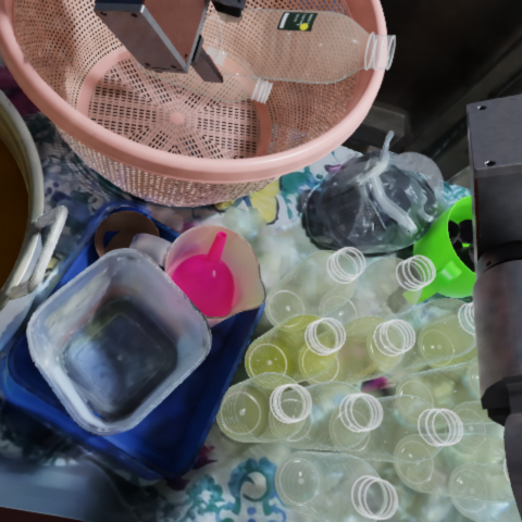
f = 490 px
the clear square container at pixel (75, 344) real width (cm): 14.7
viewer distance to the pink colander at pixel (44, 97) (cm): 40.8
